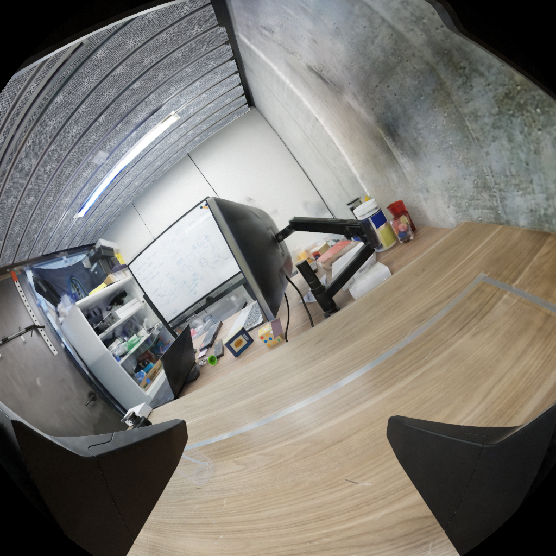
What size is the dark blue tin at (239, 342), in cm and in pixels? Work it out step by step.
Physical size: about 8.7 cm
Edge pixels: (230, 332), (245, 349)
Apparent size = sqrt((245 - 230)^2 + (349 - 332)^2) = 23 px
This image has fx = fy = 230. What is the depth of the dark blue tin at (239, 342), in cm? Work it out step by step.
Distance = focal length * physical size / apparent size = 230 * 8.7 / 23 = 87.0 cm
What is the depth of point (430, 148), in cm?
51.4
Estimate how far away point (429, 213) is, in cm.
73.5
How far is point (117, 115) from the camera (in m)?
0.993
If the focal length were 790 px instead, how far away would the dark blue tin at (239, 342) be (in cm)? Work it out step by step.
Distance = focal length * physical size / apparent size = 790 * 8.7 / 23 = 298.8 cm
